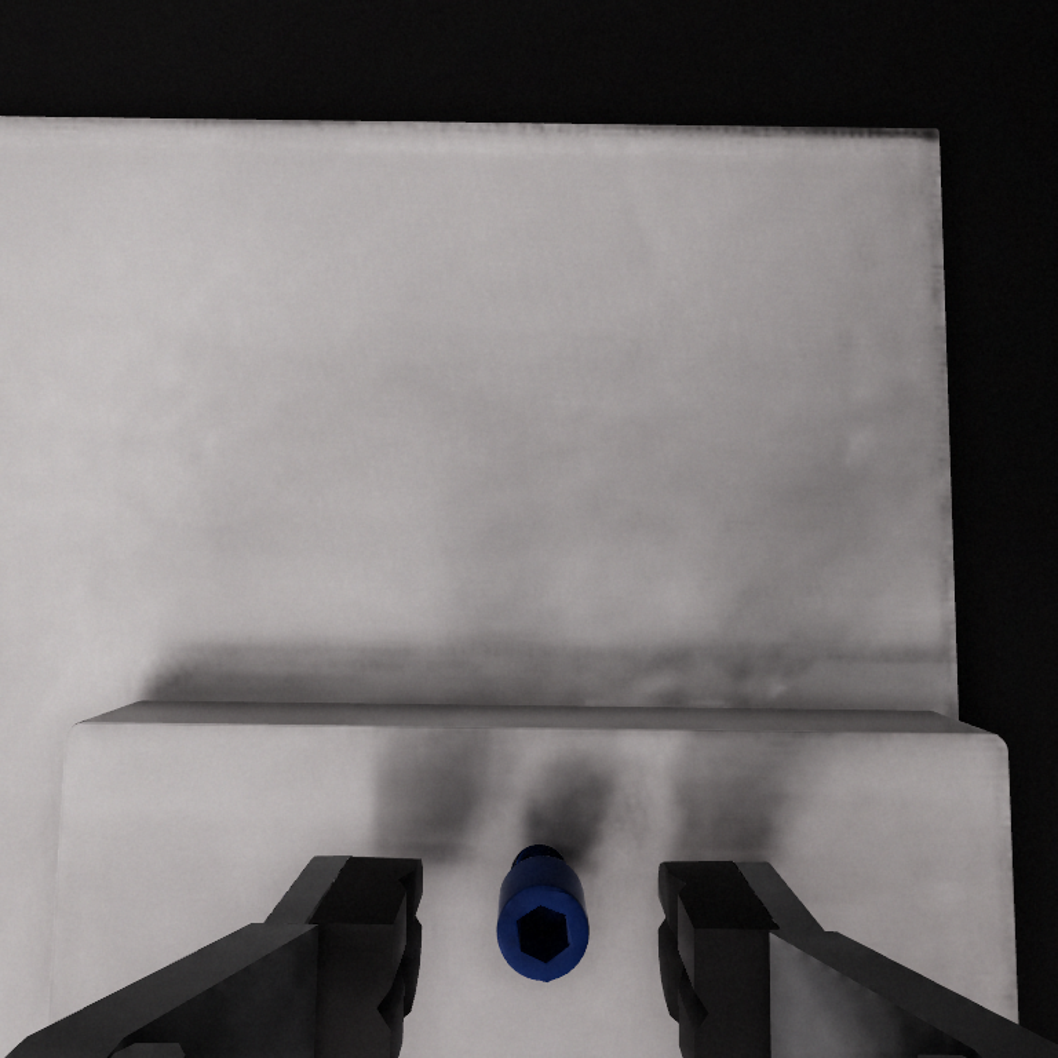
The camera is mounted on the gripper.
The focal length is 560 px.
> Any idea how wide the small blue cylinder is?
about 0.5 inches
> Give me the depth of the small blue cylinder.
about 3.1 inches
